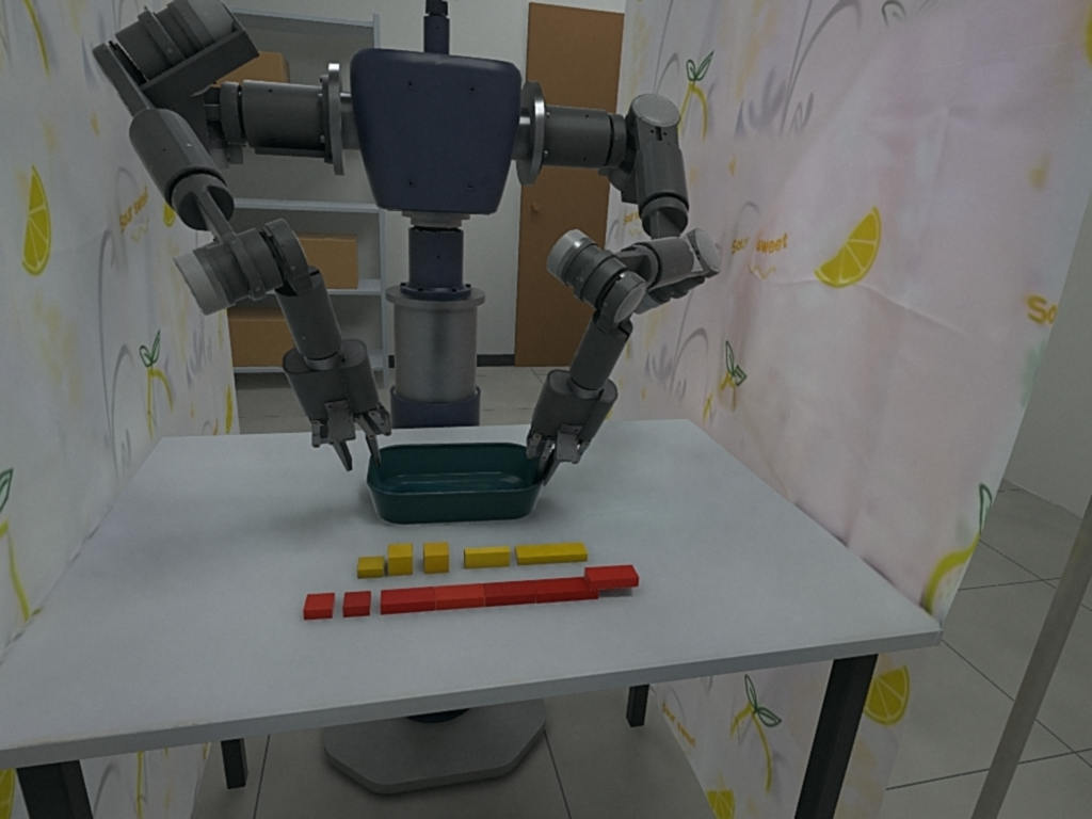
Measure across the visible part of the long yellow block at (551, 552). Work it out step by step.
True size ≈ 9.2 cm
Opposite edges: (515, 555), (587, 551)
Size in the image = √((587 - 515)² + (555 - 551)²) = 72 px
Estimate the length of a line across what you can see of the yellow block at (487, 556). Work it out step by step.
True size ≈ 5.7 cm
Opposite edges: (463, 558), (510, 556)
Size in the image = √((510 - 463)² + (558 - 556)²) = 47 px
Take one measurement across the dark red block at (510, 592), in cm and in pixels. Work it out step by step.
True size ≈ 5.7 cm
Opposite edges: (484, 595), (535, 591)
Size in the image = √((535 - 484)² + (595 - 591)²) = 51 px
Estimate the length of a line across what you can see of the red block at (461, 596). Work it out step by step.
True size ≈ 5.5 cm
Opposite edges: (435, 598), (485, 595)
Size in the image = √((485 - 435)² + (598 - 595)²) = 50 px
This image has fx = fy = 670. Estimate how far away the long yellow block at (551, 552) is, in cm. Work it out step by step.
Distance = focal length × true size / size in the image = 670 × 9.2 / 72 = 85.6 cm
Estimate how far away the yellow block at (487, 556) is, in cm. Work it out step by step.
Distance = focal length × true size / size in the image = 670 × 5.7 / 47 = 81.3 cm
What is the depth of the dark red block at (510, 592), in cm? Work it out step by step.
Distance = focal length × true size / size in the image = 670 × 5.7 / 51 = 74.9 cm
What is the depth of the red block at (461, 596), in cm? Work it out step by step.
Distance = focal length × true size / size in the image = 670 × 5.5 / 50 = 73.7 cm
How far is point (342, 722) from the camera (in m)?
0.61
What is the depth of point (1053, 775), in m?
1.48
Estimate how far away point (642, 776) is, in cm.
141.9
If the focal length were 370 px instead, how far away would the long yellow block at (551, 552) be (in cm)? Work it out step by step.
Distance = focal length × true size / size in the image = 370 × 9.2 / 72 = 47.3 cm
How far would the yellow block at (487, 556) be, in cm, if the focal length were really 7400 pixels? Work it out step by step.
Distance = focal length × true size / size in the image = 7400 × 5.7 / 47 = 897.4 cm
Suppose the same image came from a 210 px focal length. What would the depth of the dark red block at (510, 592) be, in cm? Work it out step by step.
Distance = focal length × true size / size in the image = 210 × 5.7 / 51 = 23.5 cm
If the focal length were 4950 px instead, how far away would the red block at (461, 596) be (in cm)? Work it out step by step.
Distance = focal length × true size / size in the image = 4950 × 5.5 / 50 = 544.5 cm
